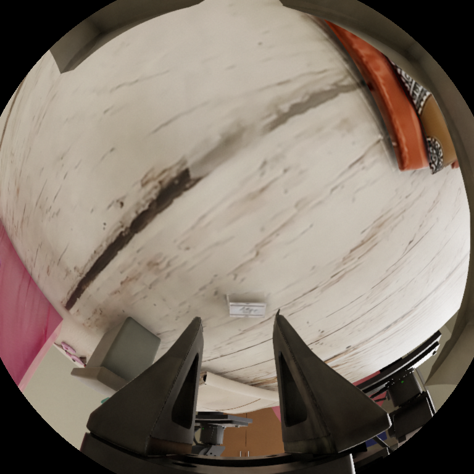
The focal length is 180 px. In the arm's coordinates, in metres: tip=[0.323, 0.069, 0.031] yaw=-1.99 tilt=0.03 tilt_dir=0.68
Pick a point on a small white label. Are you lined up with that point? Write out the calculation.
Small white label: at (234, 307)
Spot straight below the gripper: (239, 309)
Offset right in the image ≈ -0.002 m
Offset up in the image ≈ 0.001 m
Image right, in the arm's axes = (cos(yaw), sin(yaw)) = (cos(-1.99), sin(-1.99)) = (-0.407, -0.913)
Image up, in the arm's axes = (-sin(yaw), cos(yaw)) = (0.913, -0.407)
Move = offset right × image right + offset up × image up = -0.002 × (-0.407, -0.913) + 0.001 × (0.913, -0.407) = (0.002, 0.001) m
Target = tip + move = (0.323, 0.069) + (0.002, 0.001) = (0.325, 0.070) m
Length of the move = √(0.002² + 0.001²) = 0.002 m
Lined up (within 0.02 m)? 0.002 < 0.02, so yes
